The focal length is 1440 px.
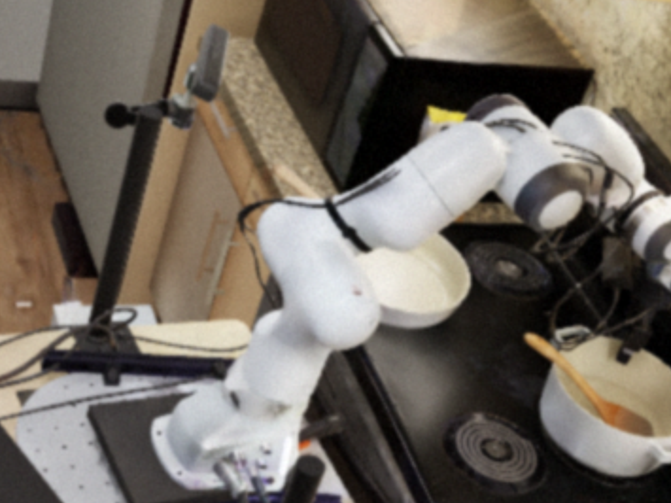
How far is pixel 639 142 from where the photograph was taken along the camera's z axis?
2.708 m

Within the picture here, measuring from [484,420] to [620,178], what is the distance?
53.2 cm

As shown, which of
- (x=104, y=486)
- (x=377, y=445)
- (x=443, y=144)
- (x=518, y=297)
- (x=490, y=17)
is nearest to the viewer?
(x=443, y=144)

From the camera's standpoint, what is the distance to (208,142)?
10.980ft

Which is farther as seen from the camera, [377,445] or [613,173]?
[377,445]

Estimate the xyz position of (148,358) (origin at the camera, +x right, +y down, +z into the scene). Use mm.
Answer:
(-293, 167, 2263)

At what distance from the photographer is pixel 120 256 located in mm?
2211

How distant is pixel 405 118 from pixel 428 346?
525mm

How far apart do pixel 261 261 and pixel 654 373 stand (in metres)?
0.932

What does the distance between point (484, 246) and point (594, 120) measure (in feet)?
2.697

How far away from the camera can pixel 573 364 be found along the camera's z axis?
8.135 ft

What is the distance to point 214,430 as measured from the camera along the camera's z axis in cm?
203.4

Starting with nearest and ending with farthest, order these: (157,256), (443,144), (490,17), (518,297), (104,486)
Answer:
(443,144)
(104,486)
(518,297)
(490,17)
(157,256)

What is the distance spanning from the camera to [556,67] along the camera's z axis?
112.87 inches

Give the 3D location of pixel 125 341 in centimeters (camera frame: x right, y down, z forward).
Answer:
(-33.7, 14.4, 232.7)

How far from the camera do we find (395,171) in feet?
6.288

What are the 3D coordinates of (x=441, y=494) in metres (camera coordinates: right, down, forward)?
(0.163, 0.374, 2.221)

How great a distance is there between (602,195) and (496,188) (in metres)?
0.146

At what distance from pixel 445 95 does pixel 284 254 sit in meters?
0.967

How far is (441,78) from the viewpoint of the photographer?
2778 millimetres

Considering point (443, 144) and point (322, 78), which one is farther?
point (322, 78)

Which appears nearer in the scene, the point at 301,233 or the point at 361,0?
the point at 301,233

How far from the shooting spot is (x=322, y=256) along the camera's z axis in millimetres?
1906
